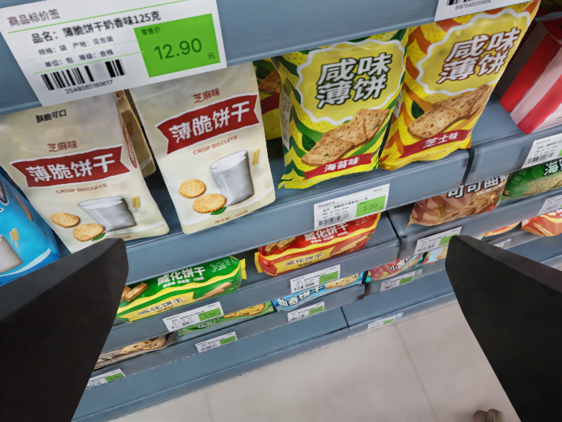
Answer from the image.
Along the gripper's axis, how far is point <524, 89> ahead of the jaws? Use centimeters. 32.3 centimeters
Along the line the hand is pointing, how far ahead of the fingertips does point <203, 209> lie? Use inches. 8.3 inches
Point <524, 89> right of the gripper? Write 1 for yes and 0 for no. 1
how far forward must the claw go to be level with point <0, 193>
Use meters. 0.181 meters
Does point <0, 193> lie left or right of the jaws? left
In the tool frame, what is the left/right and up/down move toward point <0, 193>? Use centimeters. left 19.2 centimeters, down 5.1 centimeters
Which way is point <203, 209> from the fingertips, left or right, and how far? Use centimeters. left 5.7 centimeters
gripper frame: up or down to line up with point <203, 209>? down
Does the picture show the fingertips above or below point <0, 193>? below
